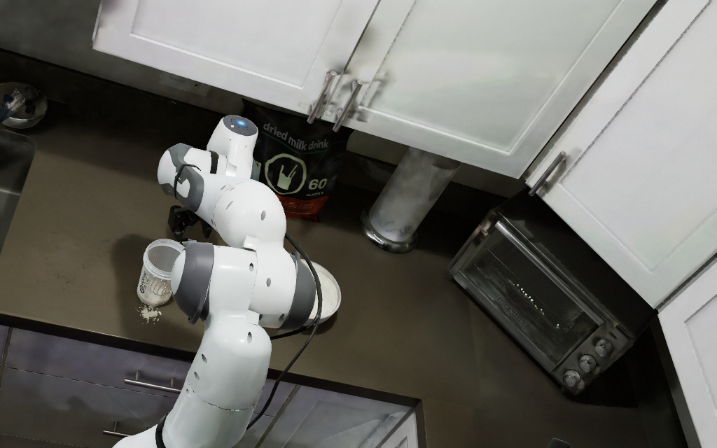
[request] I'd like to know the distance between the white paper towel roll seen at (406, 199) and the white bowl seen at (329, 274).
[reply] 0.28 m.
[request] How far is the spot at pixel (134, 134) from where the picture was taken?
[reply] 2.09 m.
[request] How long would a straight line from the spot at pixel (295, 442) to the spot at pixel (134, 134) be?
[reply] 0.86 m.
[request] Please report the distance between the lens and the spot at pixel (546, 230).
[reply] 2.04 m.
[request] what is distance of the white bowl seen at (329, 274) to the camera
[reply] 1.95 m.
